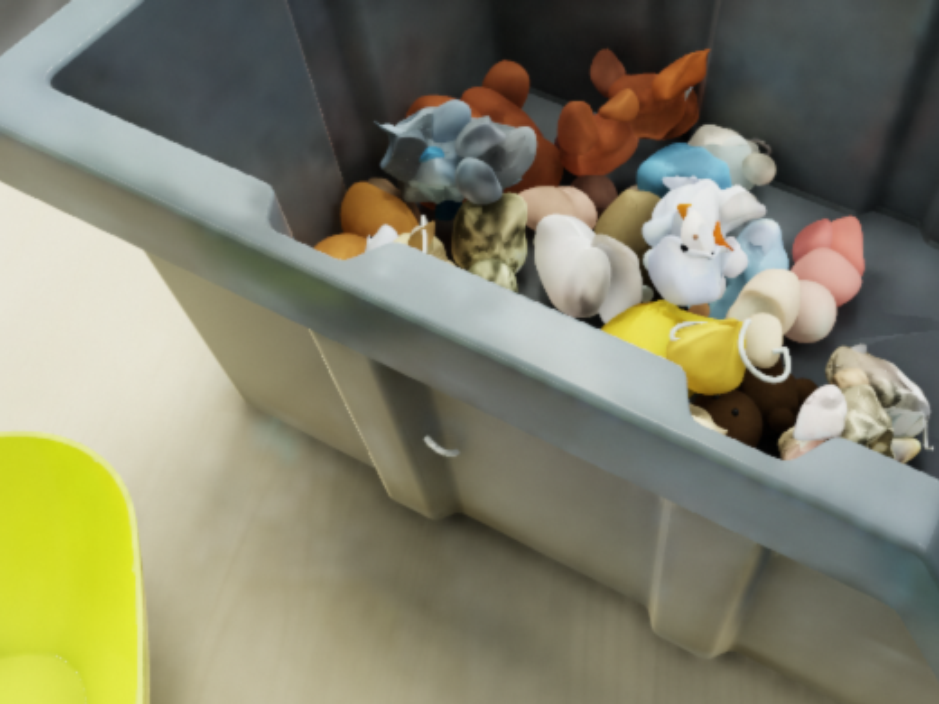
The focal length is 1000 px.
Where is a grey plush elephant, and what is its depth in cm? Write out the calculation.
Position in the image: (425, 172)
Edges: (391, 176), (535, 136)
Size in pixels = sqrt((535 - 391)**2 + (176 - 136)**2) = 149 px
Real size ~ 6.2 cm
Depth = focal length * real size / size in pixels = 1000 * 6.2 / 149 = 41.6 cm
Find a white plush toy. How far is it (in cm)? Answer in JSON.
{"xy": [567, 275], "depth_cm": 41.5}
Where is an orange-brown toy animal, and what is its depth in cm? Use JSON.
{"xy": [660, 111], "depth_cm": 44.1}
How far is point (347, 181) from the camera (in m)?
0.449
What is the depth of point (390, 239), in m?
0.392
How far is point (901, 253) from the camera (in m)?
0.461
